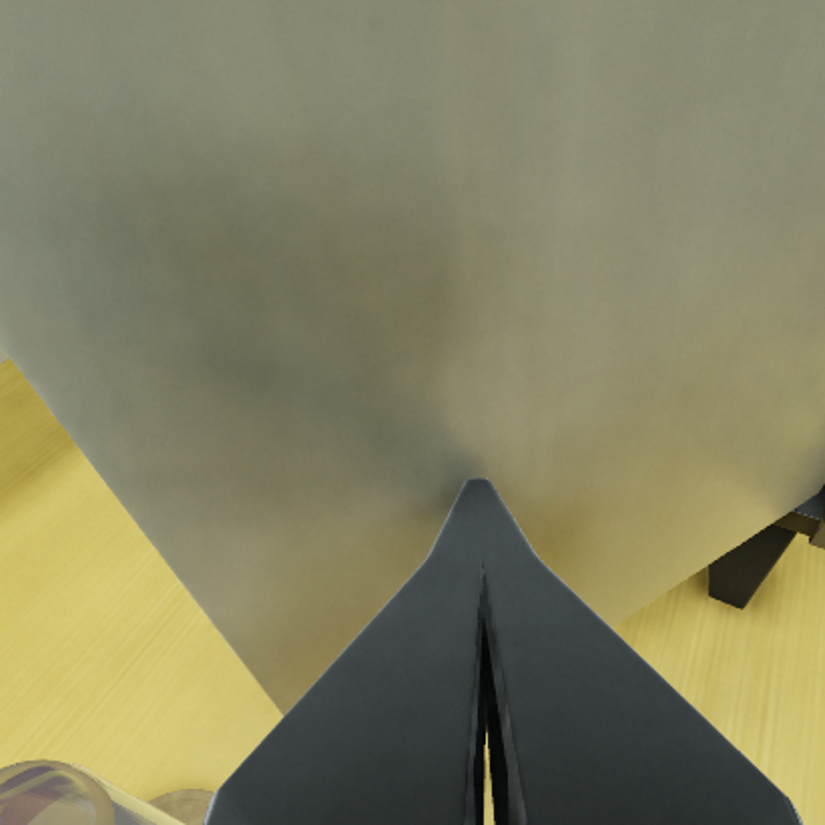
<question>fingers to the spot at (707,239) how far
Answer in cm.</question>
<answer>6.3 cm</answer>
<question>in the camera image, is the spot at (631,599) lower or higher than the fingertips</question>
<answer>lower</answer>
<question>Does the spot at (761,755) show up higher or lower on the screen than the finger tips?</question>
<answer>lower</answer>
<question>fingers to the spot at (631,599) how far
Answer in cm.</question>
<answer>12.9 cm</answer>
